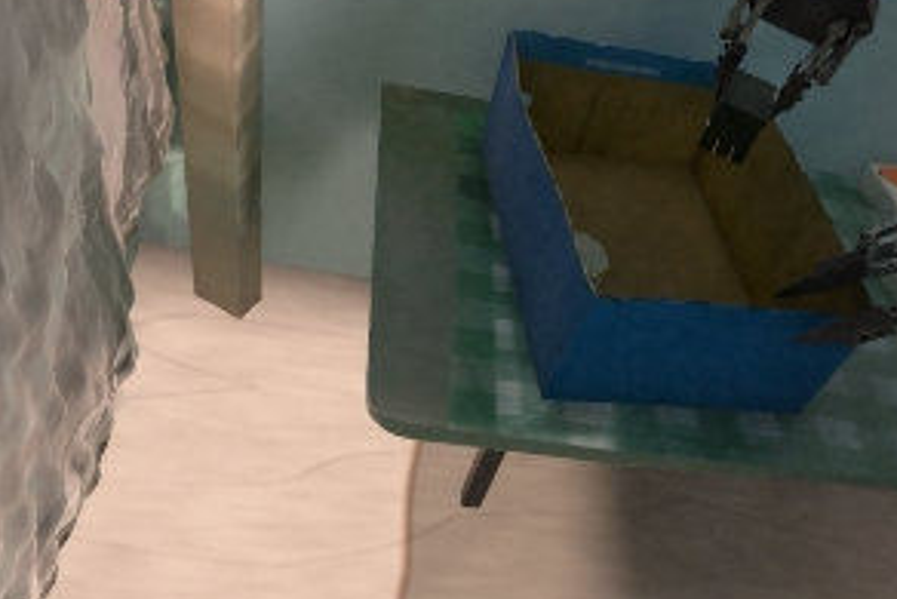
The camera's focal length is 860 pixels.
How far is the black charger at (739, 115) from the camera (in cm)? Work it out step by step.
Physical size ≈ 7.0 cm
Opposite edges: (719, 156), (759, 77)
Size in pixels = sqrt((759 - 719)^2 + (156 - 77)^2) = 89 px
Depth = focal length * physical size / size in pixels = 860 * 7.0 / 89 = 67.6 cm
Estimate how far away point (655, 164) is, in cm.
87.3
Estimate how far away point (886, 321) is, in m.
0.578
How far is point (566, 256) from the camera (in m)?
0.600
